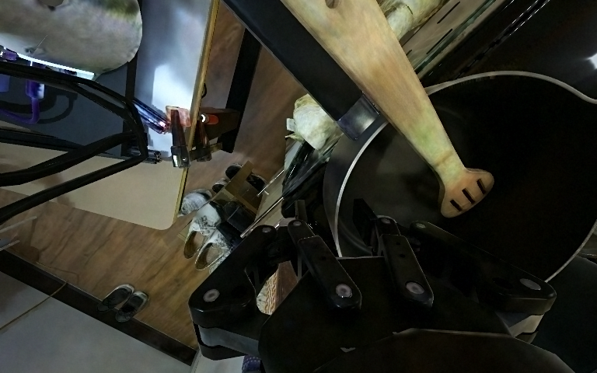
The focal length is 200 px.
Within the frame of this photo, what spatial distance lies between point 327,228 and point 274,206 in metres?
0.285

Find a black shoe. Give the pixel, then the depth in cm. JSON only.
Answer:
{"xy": [132, 303], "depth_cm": 138.1}

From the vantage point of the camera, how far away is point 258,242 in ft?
0.350

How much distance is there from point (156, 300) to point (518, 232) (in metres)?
1.921

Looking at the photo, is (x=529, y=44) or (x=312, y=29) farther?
(x=529, y=44)

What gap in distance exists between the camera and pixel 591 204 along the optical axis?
0.159 m

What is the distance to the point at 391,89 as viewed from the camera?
0.110 meters

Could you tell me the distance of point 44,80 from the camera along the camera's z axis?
6.8 centimetres

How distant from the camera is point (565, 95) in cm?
13.4

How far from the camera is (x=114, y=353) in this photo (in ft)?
4.270

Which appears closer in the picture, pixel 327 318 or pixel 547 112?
pixel 327 318

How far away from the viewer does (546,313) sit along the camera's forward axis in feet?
0.775

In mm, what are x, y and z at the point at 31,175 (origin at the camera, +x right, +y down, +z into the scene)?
(-91, -4, 70)

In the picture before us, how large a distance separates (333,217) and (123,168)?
131mm

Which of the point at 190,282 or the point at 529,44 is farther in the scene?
the point at 190,282

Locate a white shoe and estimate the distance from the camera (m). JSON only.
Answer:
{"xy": [211, 249], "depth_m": 0.776}

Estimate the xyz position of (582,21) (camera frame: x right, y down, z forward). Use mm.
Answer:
(284, -165, 204)

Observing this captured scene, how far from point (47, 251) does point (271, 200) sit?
1.627m

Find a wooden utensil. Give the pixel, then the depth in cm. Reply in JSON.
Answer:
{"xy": [386, 71], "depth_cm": 10.3}

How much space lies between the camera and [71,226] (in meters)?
1.234
